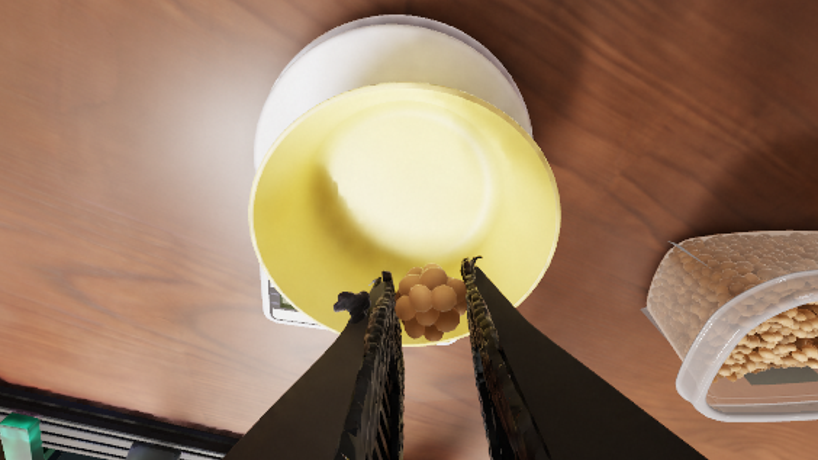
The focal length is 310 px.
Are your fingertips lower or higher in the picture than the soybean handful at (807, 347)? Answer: higher
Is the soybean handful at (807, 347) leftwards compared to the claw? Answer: no
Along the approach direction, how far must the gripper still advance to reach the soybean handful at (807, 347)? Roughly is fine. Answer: approx. 6 cm
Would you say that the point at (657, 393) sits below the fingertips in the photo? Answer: yes
